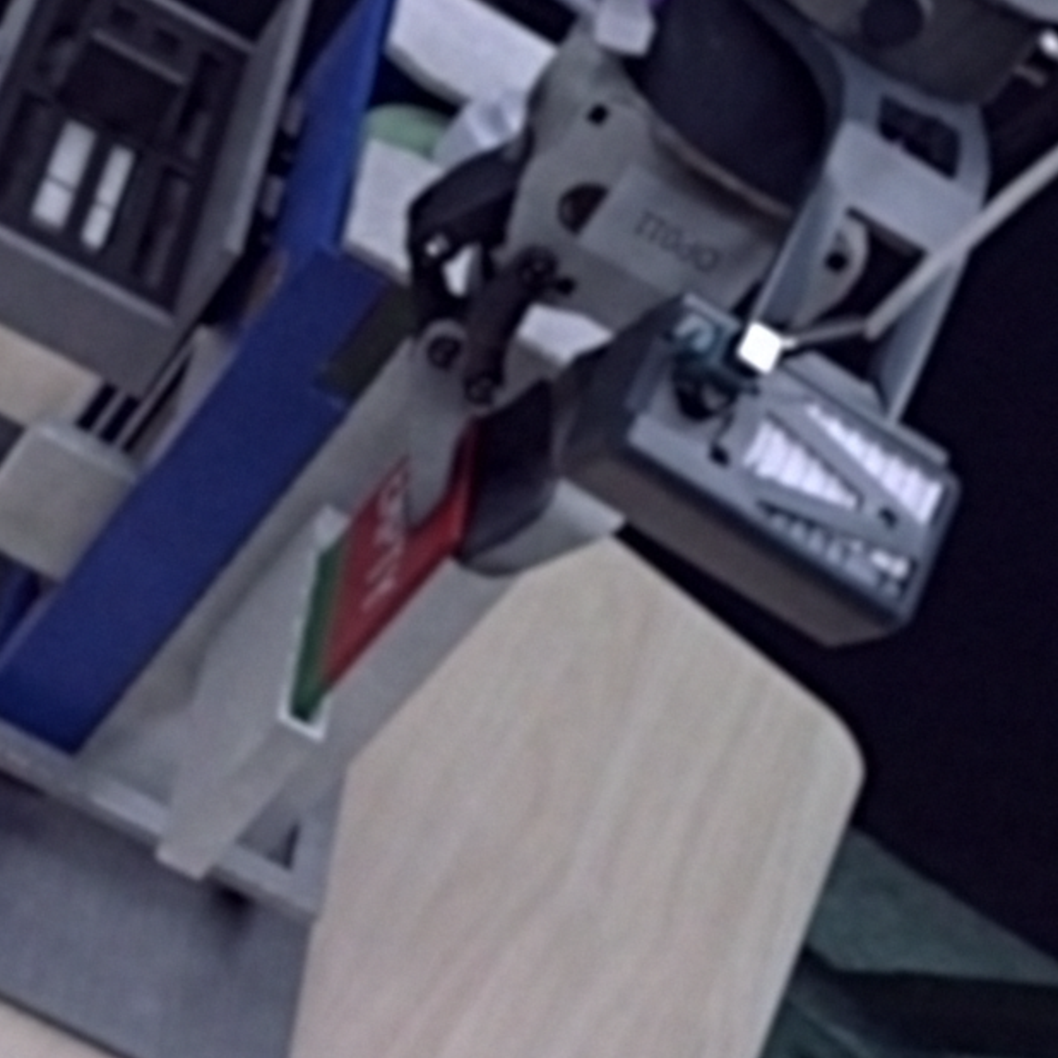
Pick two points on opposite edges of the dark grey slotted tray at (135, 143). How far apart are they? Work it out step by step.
True size ≈ 6.3 cm
Edges: (0, 84), (213, 177)
Apparent size = √((213 - 0)² + (177 - 84)²) = 232 px
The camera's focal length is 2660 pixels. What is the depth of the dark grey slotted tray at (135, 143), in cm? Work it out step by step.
Distance from the camera = focal length × true size / apparent size = 2660 × 6.3 / 232 = 72.2 cm
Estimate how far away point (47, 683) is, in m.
0.739
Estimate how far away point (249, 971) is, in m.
0.764
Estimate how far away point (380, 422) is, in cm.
66.5
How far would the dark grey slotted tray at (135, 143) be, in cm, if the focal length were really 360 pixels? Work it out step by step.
Distance from the camera = focal length × true size / apparent size = 360 × 6.3 / 232 = 9.8 cm
